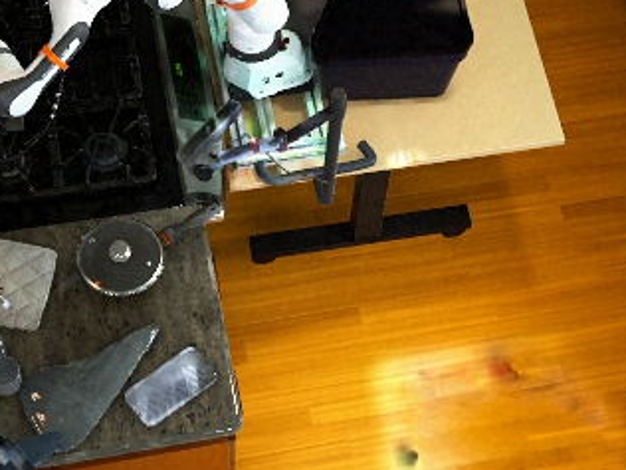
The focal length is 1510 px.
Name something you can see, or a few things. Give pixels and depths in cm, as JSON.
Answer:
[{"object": "grey cloth", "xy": [56, 391], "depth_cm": 330.7}, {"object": "glass pan lid", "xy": [127, 246], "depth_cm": 341.1}, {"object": "storage tub", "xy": [355, 80], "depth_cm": 373.8}]

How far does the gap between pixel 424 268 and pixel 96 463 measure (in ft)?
5.033

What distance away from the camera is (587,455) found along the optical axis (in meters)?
4.293

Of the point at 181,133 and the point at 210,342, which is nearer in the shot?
the point at 210,342

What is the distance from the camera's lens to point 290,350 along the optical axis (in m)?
4.399

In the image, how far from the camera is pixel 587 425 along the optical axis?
4.335 metres

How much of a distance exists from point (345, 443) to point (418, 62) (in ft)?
3.893

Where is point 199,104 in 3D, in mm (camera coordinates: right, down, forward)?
(-280, -321, 3736)

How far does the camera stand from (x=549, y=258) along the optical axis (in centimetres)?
457.8

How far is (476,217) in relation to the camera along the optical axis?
463.2 cm

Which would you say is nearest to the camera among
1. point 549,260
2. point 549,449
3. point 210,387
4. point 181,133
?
point 210,387

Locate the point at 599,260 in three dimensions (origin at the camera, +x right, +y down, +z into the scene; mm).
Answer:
(869, 78, 4583)

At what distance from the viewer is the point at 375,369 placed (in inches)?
172.57

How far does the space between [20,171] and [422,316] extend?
1.434 meters

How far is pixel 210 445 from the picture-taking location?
3.332 metres

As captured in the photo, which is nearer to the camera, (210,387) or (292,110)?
(210,387)

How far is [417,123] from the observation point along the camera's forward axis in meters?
3.814

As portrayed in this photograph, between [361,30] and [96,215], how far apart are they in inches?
30.46
